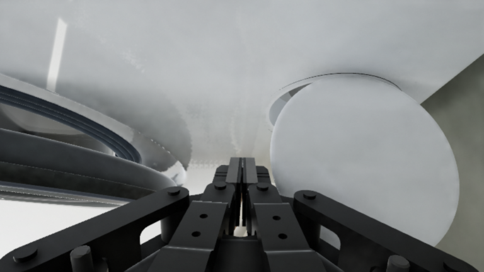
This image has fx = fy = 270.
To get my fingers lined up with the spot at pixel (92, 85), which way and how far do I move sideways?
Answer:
left by 0.112 m
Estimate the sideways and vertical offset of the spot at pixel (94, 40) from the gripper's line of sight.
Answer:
left by 0.087 m, then up by 0.075 m
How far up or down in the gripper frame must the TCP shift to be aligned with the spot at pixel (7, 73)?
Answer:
up by 0.055 m
